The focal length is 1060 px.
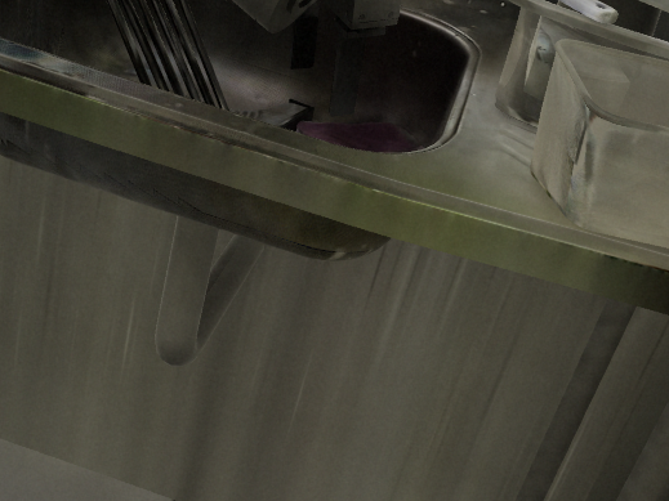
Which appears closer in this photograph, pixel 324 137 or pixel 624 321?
pixel 324 137

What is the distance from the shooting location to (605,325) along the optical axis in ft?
3.855

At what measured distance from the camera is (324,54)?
1.075 meters

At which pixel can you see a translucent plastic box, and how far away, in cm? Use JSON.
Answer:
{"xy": [619, 124], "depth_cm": 62.8}

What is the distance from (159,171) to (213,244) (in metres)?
0.213

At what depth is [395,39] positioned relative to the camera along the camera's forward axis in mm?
1054

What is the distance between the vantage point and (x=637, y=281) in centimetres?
66.8

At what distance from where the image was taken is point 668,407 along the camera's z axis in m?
0.799

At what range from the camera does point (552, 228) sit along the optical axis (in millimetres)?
679

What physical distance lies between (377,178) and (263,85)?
1.395ft

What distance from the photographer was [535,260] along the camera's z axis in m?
0.677

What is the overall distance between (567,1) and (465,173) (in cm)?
16.2

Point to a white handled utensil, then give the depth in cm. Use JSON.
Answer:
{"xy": [591, 5], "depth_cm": 78.0}

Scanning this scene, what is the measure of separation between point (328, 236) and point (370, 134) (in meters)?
0.267

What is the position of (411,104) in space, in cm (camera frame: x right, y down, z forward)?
(7.8, -14.7, 106.7)

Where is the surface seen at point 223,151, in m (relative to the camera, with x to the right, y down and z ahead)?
(-0.072, -0.065, 0.690)

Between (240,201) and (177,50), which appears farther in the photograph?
(177,50)

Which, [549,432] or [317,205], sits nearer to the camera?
[317,205]

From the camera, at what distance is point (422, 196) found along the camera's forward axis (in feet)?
2.246
